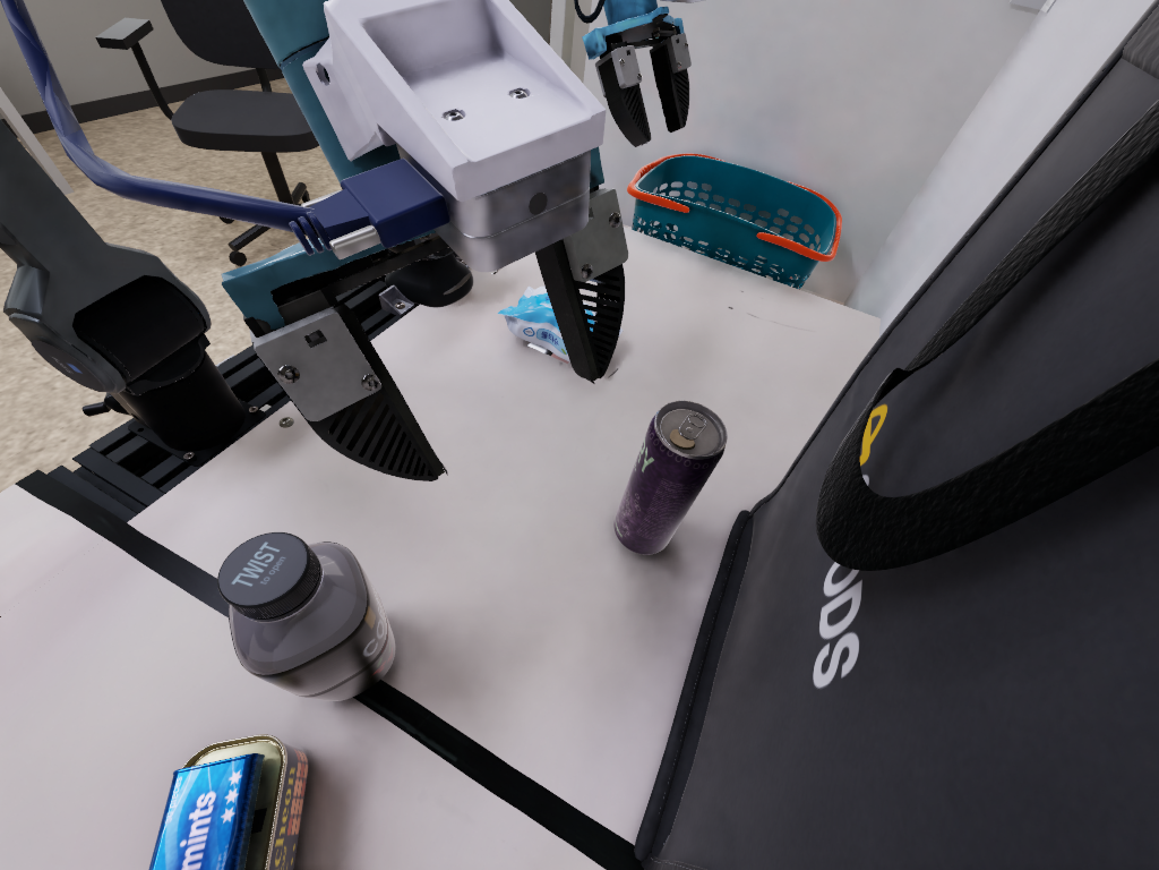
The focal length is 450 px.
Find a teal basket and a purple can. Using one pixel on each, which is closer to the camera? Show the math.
Teal basket: pixel (754, 187), depth ≈ 92.4 cm
Purple can: pixel (675, 437), depth ≈ 31.8 cm
Compare the depths: 31.8 < 92.4
Closer to the camera: purple can
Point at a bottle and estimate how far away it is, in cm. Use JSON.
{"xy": [359, 655], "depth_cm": 27.0}
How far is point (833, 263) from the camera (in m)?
0.99
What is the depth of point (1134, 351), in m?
0.11
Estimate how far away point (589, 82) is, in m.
0.97
